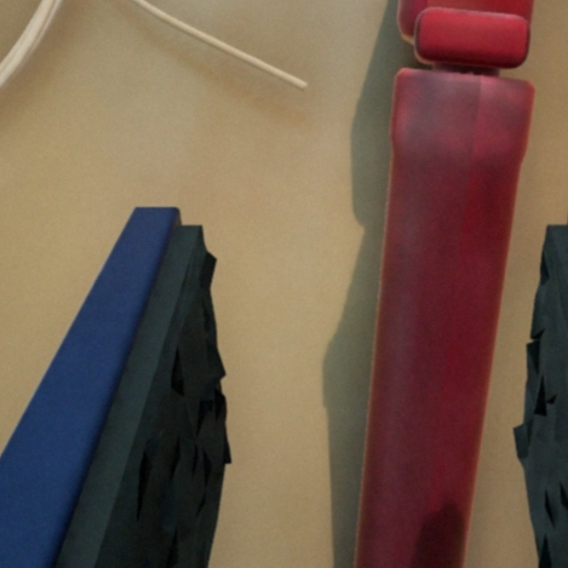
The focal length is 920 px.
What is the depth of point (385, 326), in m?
0.101
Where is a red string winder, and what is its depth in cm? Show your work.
Pixel: (424, 308)
Edges: (380, 272), (504, 282)
Size in pixels = √((504 − 380)² + (282 − 272)²) = 124 px
Actual size ≈ 1.4 cm
Distance = focal length × actual size / size in pixels = 920 × 1.4 / 124 = 10.4 cm
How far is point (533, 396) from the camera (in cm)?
8.0
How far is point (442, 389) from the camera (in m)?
0.100
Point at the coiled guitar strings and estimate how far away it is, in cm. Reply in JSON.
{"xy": [40, 26], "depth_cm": 13.8}
